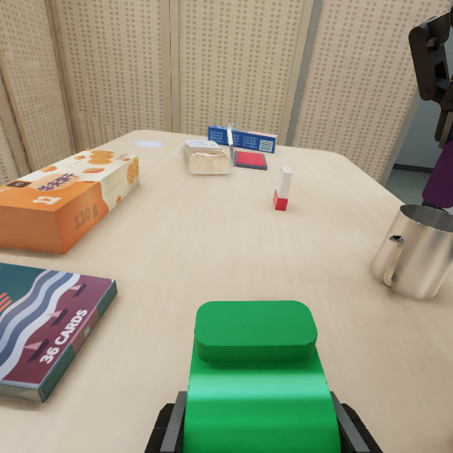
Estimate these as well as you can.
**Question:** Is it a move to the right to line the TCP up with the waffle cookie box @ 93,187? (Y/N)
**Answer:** N

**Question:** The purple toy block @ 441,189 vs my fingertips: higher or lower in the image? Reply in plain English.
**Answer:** In the image, the purple toy block @ 441,189 appears higher than the fingertips.

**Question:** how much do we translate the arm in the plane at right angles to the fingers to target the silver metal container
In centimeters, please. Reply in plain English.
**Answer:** To center the silver metal container on the tool axis, the gripper moves 17.8 centimetres to the right and 6.8 centimetres up.

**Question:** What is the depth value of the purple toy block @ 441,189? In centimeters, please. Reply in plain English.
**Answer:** The distance from the camera to the purple toy block @ 441,189 is 24.2 centimetres.

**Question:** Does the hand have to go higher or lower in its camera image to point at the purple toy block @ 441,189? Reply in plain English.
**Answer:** For the jaws to point directly at the purple toy block @ 441,189, the camera frame direction is up.

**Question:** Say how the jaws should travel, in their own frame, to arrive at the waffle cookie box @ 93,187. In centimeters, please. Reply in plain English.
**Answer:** The hand-frame displacement from the fingertips to the waffle cookie box @ 93,187 is 18.1 centimetres to the left, 13.7 centimetres up and 19.3 centimetres forward.

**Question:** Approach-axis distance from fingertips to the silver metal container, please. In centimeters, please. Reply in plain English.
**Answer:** The gripper's remaining advance to be level with the silver metal container is 12.9 centimetres.

